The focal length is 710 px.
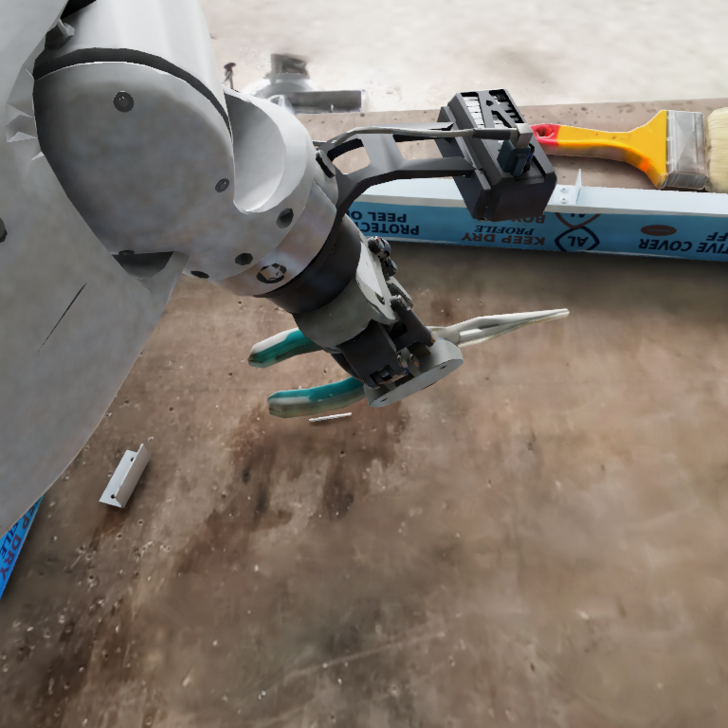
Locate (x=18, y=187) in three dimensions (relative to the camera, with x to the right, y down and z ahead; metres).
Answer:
(-0.087, -0.045, 0.180)

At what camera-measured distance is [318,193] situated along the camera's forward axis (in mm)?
295

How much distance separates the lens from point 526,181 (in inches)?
12.80

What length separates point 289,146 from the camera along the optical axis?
28.5cm

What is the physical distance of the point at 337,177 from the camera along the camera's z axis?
0.324 meters

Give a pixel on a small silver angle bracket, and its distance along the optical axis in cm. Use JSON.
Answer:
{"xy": [127, 470], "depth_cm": 48.9}

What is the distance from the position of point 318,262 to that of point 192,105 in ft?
0.365

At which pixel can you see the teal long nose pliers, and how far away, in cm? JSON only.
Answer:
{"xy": [318, 402], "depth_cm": 42.2}

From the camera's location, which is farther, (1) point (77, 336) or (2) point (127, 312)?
(2) point (127, 312)

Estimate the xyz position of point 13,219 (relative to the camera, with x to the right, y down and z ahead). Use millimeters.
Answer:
(-88, -36, 180)

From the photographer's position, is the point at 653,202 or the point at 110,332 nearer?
the point at 110,332

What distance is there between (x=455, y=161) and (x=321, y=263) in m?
0.079

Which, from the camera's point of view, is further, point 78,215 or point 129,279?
point 129,279

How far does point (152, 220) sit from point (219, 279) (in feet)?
0.199

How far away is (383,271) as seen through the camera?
1.380 feet

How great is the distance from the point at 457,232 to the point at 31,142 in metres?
0.464

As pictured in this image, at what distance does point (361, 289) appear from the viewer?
1.110 feet

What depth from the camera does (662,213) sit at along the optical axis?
571 mm

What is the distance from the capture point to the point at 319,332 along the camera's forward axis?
0.345 m
